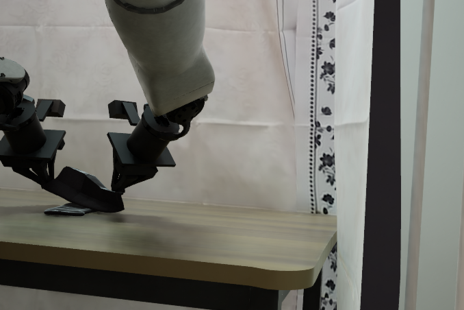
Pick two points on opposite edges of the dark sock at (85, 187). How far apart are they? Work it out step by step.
Real size ≈ 5.8 cm
Edges: (79, 205), (91, 174)
Apparent size = sqrt((91 - 79)^2 + (205 - 174)^2) = 33 px
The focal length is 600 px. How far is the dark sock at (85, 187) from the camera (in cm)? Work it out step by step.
Distance from the camera = focal length * real size / apparent size = 600 * 5.8 / 33 = 105.5 cm
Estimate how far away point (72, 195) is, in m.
1.03
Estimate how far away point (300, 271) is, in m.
0.62
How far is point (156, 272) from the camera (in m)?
0.65
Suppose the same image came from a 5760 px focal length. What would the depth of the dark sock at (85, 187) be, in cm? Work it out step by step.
Distance from the camera = focal length * real size / apparent size = 5760 * 5.8 / 33 = 1012.4 cm
